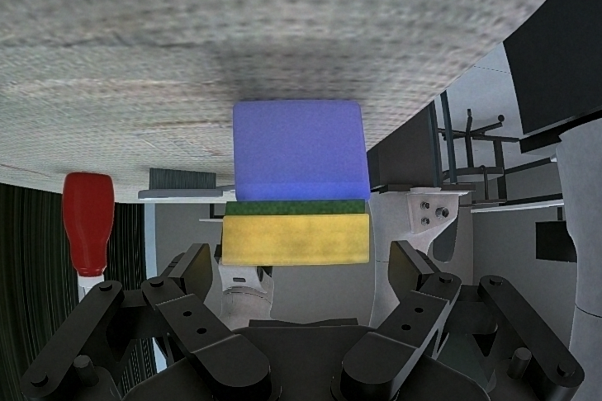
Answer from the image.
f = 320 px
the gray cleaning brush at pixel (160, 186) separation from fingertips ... 25.5 cm
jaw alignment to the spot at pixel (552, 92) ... right: 19.7 cm, up: 9.7 cm
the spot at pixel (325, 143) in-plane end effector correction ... right: 1.3 cm, up: 5.2 cm
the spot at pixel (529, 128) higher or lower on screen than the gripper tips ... higher
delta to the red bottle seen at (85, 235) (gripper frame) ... left: 27.2 cm, down: 7.1 cm, forward: 18.3 cm
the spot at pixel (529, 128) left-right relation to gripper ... right
